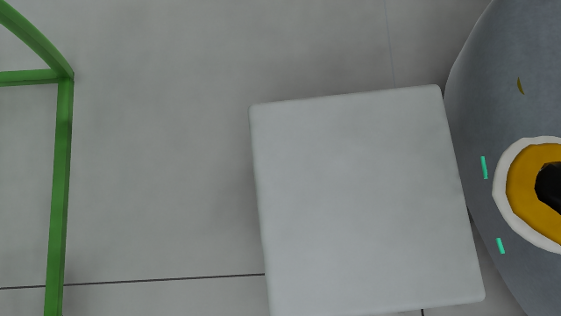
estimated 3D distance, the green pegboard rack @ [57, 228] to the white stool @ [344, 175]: 42.1 cm.
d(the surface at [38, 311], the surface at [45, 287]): 3.2 cm.
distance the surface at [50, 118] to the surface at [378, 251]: 53.8 cm.
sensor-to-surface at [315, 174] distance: 57.9 cm.
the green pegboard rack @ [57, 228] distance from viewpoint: 72.9 cm.
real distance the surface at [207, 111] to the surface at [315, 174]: 27.9 cm.
